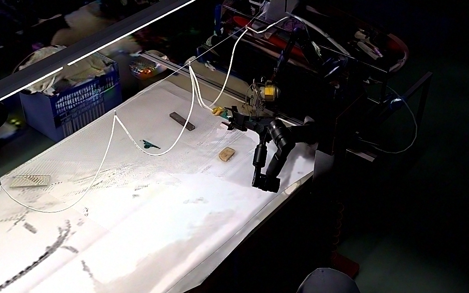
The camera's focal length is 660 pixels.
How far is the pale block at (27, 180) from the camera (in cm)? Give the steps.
True size ≈ 22.6 cm
Opposite edges: (12, 181), (49, 180)
Size in the image = √((49 - 12)² + (181 - 180)²) = 37 px
Distance = focal length × true size / size in the image = 660 × 22.6 / 37 = 403.1 cm
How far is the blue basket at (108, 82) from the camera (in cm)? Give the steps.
True size ≈ 92.9 cm
Opposite edges: (27, 123), (119, 74)
Size in the image = √((119 - 27)² + (123 - 74)²) = 104 px
Distance = focal length × true size / size in the image = 660 × 92.9 / 104 = 589.6 cm
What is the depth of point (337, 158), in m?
3.84
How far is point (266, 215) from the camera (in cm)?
392.1
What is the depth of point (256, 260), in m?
4.40
